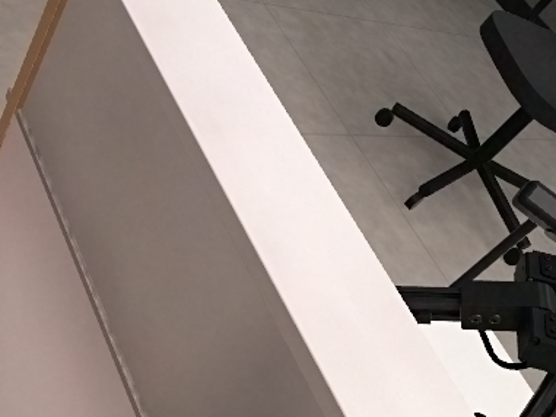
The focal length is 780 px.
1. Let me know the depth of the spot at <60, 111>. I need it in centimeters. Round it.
It's 51 centimetres away.
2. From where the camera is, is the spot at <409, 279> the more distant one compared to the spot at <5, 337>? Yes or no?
Yes.
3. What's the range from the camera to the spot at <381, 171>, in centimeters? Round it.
Looks like 238 centimetres.
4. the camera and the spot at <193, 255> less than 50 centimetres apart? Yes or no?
Yes.
